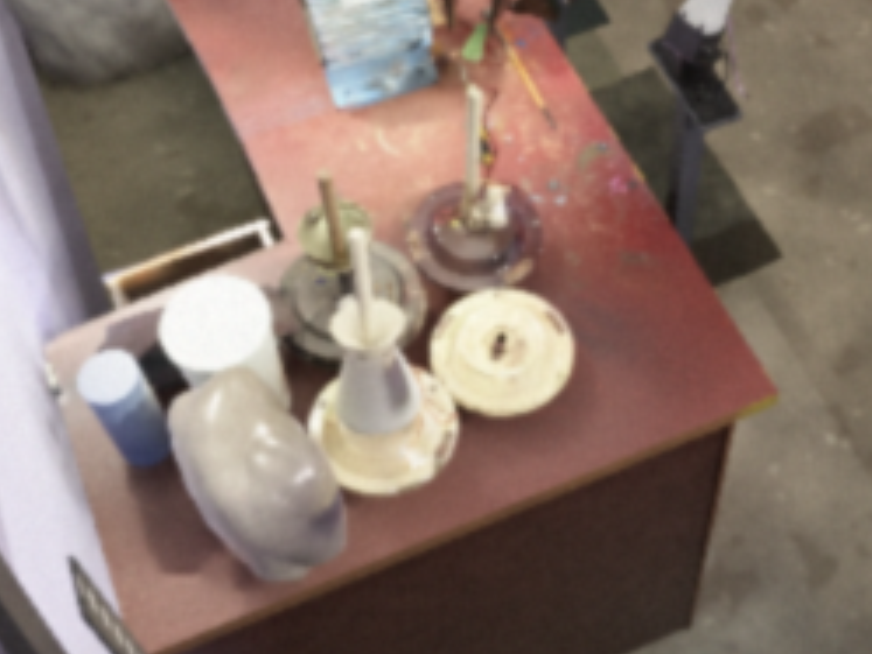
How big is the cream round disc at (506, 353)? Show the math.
Physical size ≈ 20.6 cm
Edges: (431, 353), (573, 353)
Size in the image = 573 - 431 = 142 px
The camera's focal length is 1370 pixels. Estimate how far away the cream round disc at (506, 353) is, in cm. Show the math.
Depth = focal length × physical size / size in the image = 1370 × 20.6 / 142 = 198.7 cm
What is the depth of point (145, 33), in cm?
360.2
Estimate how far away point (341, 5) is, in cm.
217.7
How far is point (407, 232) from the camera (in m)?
2.107
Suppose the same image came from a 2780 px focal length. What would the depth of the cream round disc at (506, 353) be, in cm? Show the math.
Depth = focal length × physical size / size in the image = 2780 × 20.6 / 142 = 403.3 cm
